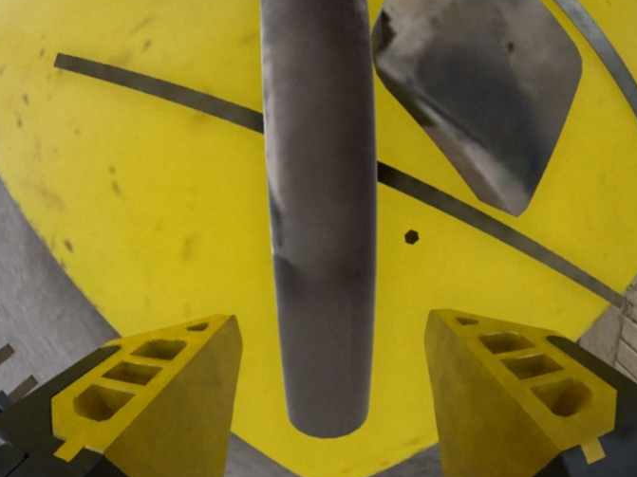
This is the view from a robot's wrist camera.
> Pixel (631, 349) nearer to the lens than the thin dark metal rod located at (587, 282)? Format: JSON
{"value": false}
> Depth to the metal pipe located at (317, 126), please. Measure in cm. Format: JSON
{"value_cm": 7.2}
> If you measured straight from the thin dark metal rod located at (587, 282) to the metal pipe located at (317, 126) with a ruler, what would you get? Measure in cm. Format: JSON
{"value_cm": 13.7}
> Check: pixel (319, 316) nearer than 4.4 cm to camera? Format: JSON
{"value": false}
